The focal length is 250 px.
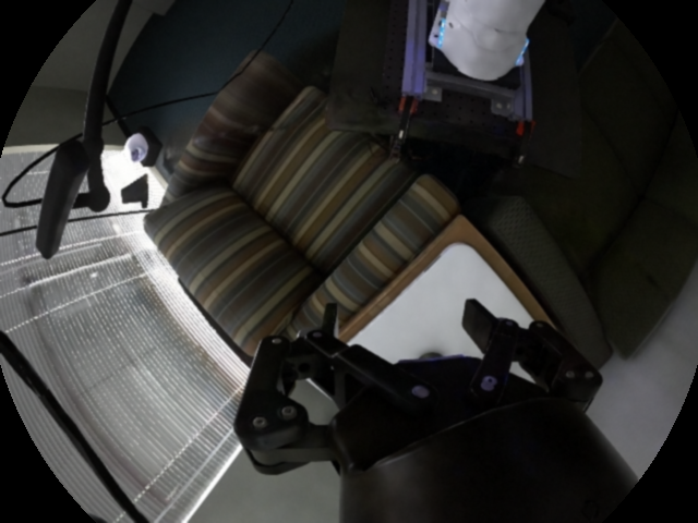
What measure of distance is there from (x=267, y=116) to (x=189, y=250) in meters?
0.54

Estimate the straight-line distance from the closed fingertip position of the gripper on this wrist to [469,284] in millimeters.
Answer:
441

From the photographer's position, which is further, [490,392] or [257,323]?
[257,323]

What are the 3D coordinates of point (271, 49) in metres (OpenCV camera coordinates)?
(-0.482, -1.311, 1.106)

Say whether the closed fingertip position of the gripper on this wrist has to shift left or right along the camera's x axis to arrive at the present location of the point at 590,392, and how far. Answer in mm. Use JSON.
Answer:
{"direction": "right", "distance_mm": 59}

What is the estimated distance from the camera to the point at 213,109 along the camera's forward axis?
0.62 m

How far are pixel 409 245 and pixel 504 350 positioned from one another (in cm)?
53.0

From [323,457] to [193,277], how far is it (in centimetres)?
72.5

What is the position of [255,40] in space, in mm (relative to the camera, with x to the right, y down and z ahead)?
(-609, -1441, 1105)

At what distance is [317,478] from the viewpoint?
0.76 metres

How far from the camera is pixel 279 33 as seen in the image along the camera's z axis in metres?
1.06

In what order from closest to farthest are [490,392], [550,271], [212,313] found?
[490,392]
[550,271]
[212,313]

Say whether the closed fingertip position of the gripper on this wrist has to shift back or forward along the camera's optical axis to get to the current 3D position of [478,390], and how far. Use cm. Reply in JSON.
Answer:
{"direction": "back", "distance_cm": 10.5}

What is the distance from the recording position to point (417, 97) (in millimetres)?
401

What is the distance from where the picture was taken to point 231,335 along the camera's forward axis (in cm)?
64.1

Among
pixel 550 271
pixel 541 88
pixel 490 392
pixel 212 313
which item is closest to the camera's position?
pixel 490 392

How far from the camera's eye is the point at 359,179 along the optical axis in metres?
0.77

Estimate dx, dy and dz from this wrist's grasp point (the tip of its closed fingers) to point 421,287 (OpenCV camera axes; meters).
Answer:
(0.133, 0.029, 0.394)

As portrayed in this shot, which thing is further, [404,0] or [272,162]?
[272,162]

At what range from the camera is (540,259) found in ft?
1.73

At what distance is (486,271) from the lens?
52.0 cm

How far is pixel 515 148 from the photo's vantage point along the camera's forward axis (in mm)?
400

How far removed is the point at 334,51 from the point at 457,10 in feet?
3.89

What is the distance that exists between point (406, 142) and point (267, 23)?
1.28 m

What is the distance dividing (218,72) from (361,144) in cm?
138.4

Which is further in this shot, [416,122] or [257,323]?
[257,323]

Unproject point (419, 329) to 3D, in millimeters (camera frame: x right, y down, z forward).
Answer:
(175, 169, 591)
